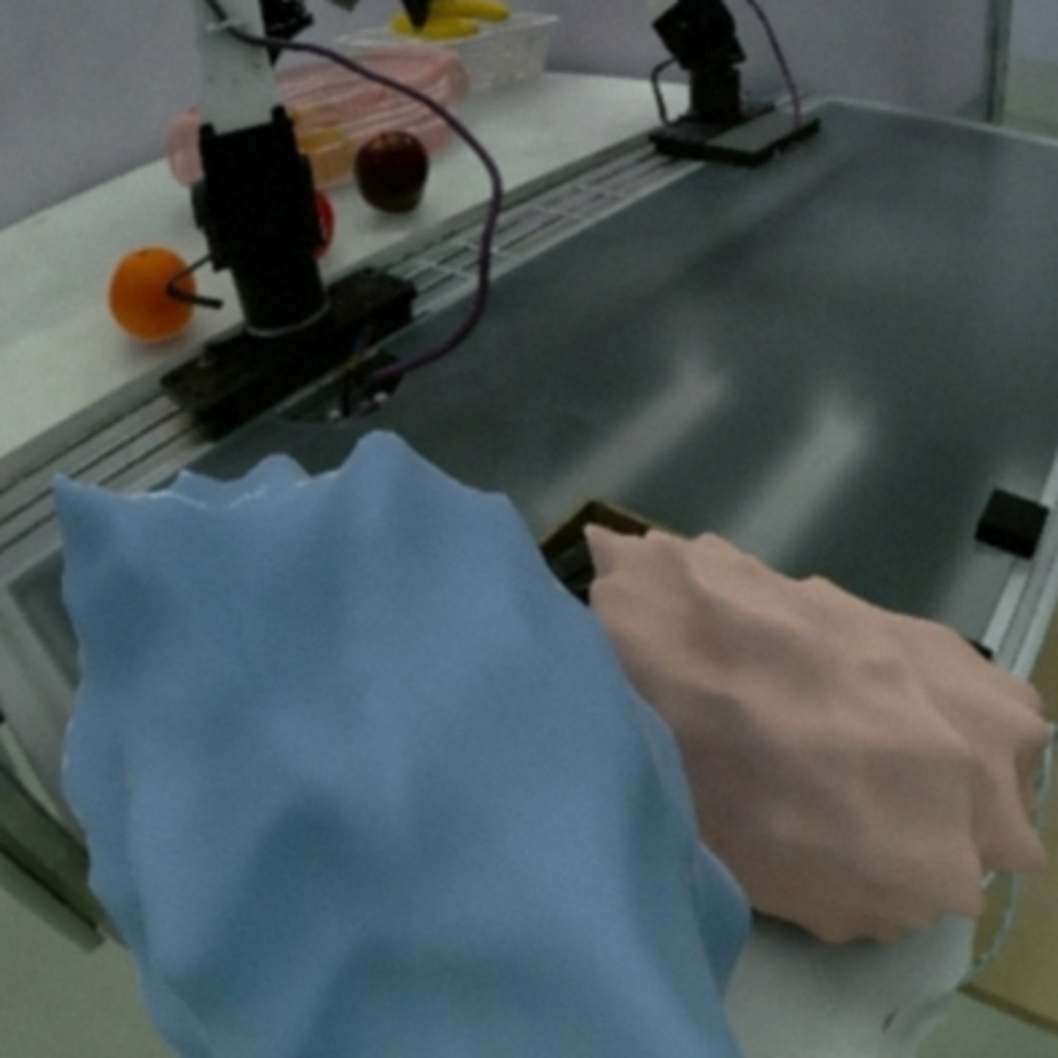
What's the straight distance from the bananas at x=399, y=25 over to the dark red apple at x=389, y=170? Report lengths in cm. Tell me briefly.
=> 56.8 centimetres or so.
Give your best guess for how wide the dark red apple at x=389, y=170 is. Report lengths in cm. Tell me briefly.
=> Around 7.5 centimetres, I'd say.
Out of the blue cloth at x=386, y=636 and the dark red apple at x=389, y=170, which is closer in? Tell me briefly.
=> The blue cloth is closest.
